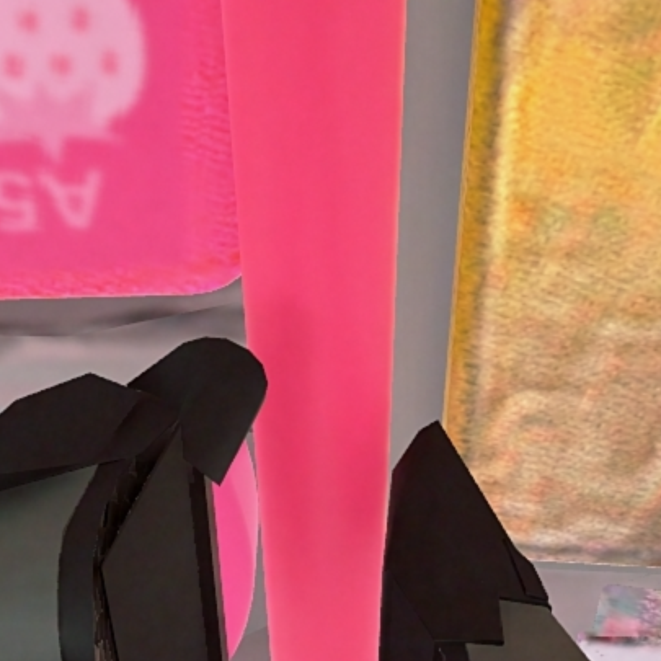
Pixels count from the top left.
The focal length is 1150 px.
Question: what is distance of the pink stick at pixel (297, 13) to the camera
Answer: 9 centimetres, roughly.

Question: what is distance of point (279, 598) to the camera
Answer: 14 centimetres, roughly.

Question: what is distance of point (617, 642) to the camera
Answer: 19 centimetres, roughly.

Question: what is distance of point (586, 162) to the camera
Answer: 14 centimetres, roughly.

Question: what is distance of point (8, 335) to the camera
Answer: 16 centimetres, roughly.

Question: what is distance of point (545, 248) to the camera
Answer: 14 centimetres, roughly.

Question: What's the z-distance of point (128, 594) from the camera?
Answer: It's 9 centimetres away.

Question: How far is point (279, 598) from the pink stick at pixel (297, 13)?
Answer: It comes to 7 centimetres.

